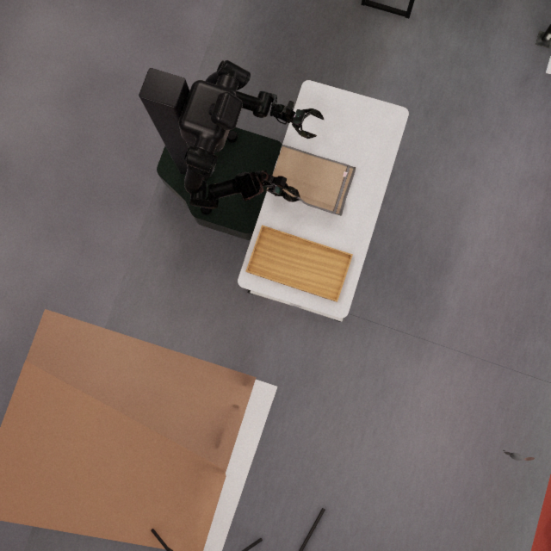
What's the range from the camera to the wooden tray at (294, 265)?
~3.81 meters

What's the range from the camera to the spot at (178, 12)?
~4.93 meters

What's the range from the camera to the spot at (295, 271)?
~3.80 meters

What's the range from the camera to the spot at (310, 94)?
~3.97 meters

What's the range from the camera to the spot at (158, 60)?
~4.87 meters

